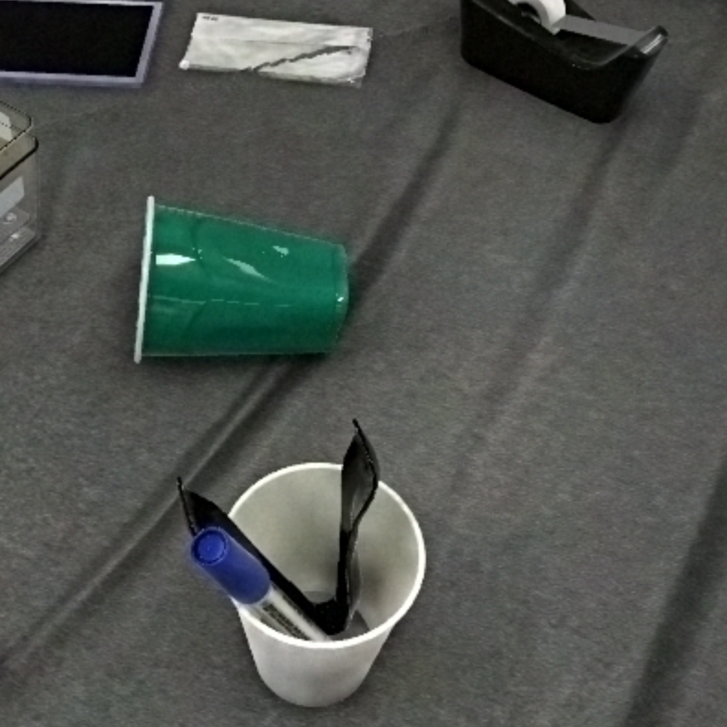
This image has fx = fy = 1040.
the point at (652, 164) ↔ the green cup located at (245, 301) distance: 34.2 centimetres
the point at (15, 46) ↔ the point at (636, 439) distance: 55.4 centimetres
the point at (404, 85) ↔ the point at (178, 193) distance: 20.1 centimetres
